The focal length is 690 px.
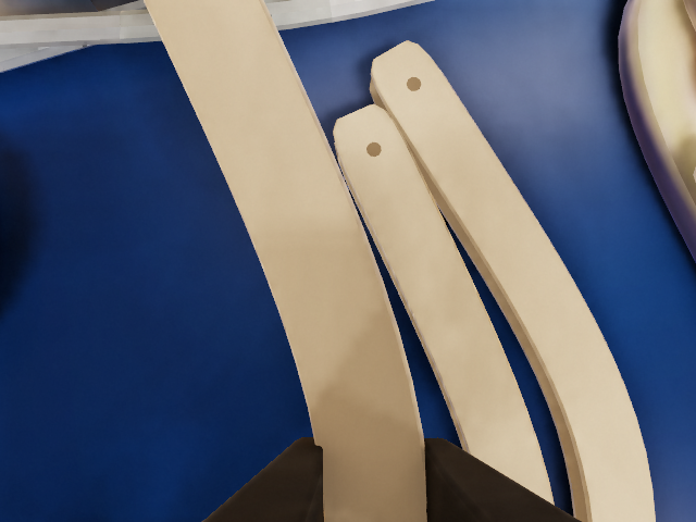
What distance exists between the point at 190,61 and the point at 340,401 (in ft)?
0.128

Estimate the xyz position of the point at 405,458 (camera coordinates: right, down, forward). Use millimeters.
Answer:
(6, 20, 72)

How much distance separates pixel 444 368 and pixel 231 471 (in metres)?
0.043

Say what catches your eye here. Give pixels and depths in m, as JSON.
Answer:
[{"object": "white cable", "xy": [72, 29], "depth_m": 0.117}]

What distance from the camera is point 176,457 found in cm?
12.3

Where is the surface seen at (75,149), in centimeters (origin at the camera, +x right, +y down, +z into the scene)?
(-5.1, -2.1, 13.0)

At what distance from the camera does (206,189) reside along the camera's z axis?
129 mm

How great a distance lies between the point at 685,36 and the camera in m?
0.120

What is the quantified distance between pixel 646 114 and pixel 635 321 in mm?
37

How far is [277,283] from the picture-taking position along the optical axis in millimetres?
72

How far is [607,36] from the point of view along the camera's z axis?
13.1 cm

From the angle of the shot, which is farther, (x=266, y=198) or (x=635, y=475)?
(x=635, y=475)

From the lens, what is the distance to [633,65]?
0.399 ft

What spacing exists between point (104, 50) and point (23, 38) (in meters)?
0.017

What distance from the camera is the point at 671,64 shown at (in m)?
0.119

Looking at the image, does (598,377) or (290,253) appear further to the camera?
(598,377)

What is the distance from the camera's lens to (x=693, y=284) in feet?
0.414
